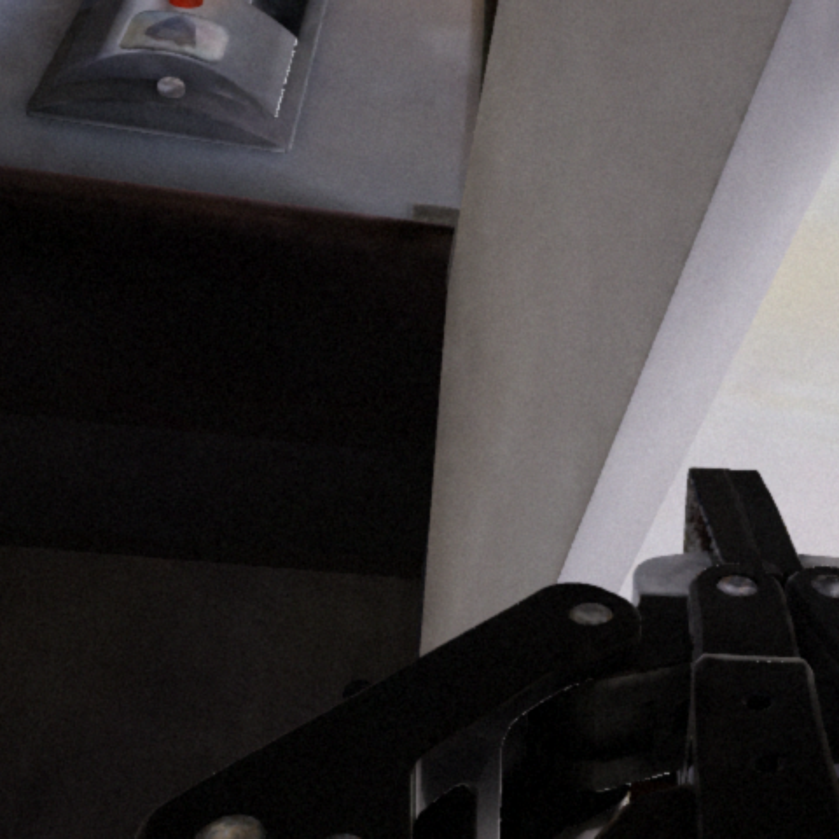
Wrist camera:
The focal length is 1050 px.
[request] What's the approach-axis offset to the spot at pixel 338,112 from the fingertips? [inches] Return JSON.
[reply] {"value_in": 14.1}
[request] How far laterally do the gripper fingers have to travel to be aligned with the spot at pixel 338,112? [inches] Return JSON. Count right as positive.
[reply] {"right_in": -4.7}
[request] Give the depth of the spot at pixel 289,471 relative to the camera. [inches] Return JSON.
[reply] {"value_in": 22.2}
[request] Which side of the fingers is the spot at pixel 289,471 on, and how far over? [inches] Return JSON. Use signs: + is right.
[reply] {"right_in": -6.4}
